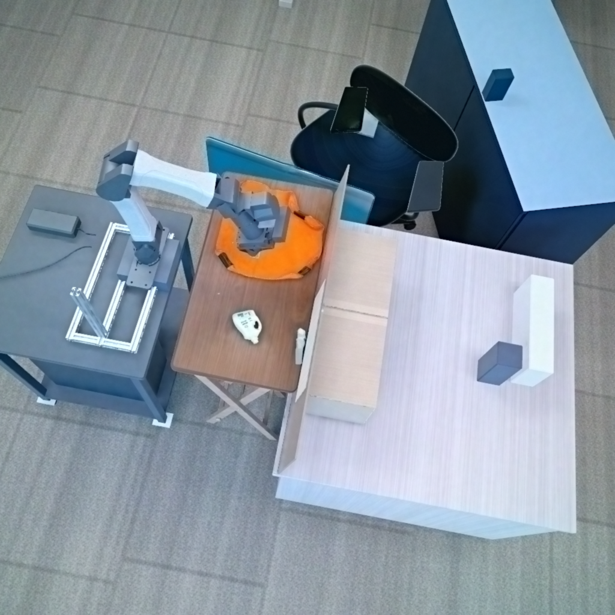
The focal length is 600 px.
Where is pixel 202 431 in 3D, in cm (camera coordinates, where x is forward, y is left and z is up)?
(224.5, 39.4, -46.6)

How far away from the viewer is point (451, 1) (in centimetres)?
225.4

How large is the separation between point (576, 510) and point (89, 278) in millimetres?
1915

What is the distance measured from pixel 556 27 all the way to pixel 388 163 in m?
0.845

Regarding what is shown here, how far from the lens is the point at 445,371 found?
172.8 centimetres

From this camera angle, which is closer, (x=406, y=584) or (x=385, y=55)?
(x=406, y=584)

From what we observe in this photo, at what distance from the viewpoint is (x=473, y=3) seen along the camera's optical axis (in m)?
2.259

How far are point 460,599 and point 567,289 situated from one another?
3.717ft

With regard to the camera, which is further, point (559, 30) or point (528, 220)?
point (559, 30)

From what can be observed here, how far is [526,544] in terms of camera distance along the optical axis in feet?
7.139

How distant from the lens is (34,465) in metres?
2.148

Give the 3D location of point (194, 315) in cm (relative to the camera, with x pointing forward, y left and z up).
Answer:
(161.6, 30.5, -2.2)

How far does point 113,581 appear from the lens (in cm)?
201.9

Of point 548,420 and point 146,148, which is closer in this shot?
point 548,420

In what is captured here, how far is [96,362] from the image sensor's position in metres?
1.611

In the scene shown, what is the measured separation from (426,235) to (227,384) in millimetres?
1132

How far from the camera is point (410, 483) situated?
5.222 feet
